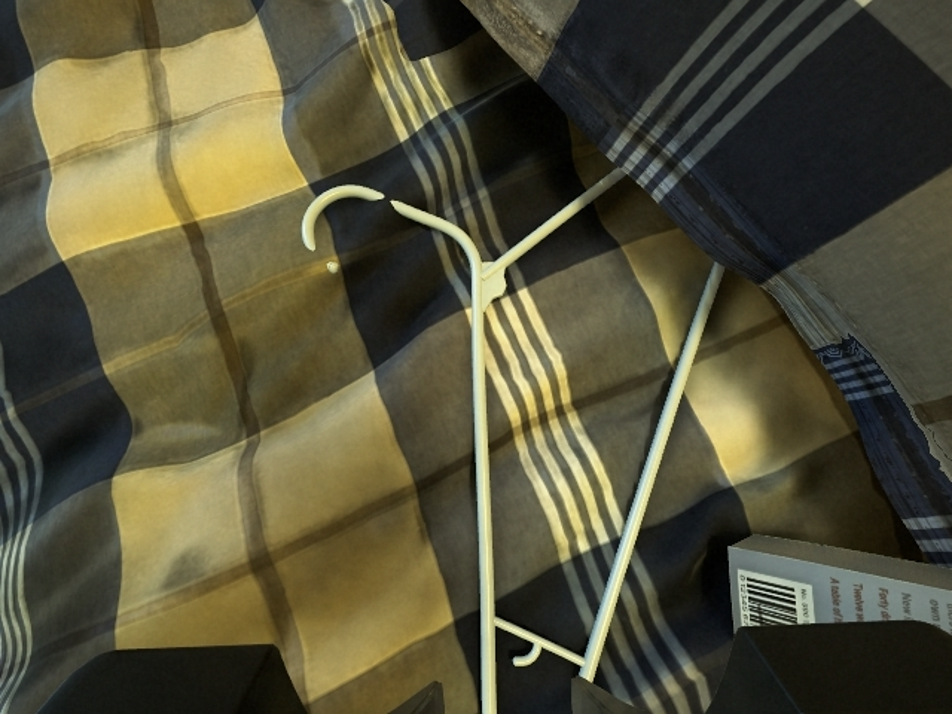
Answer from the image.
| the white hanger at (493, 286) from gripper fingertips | 19 centimeters |
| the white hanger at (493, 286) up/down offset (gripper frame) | up: 9 centimeters |
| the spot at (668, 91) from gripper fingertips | 24 centimeters |
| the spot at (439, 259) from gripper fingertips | 22 centimeters |
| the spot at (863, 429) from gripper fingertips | 18 centimeters |
